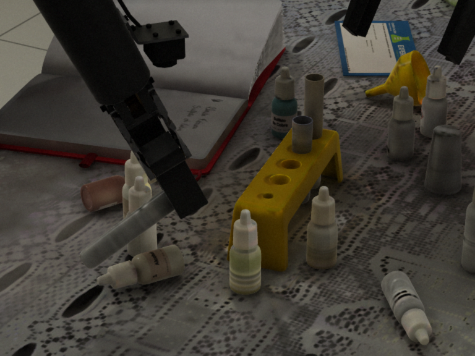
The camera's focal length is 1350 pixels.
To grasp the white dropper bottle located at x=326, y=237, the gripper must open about 0.9 inches.
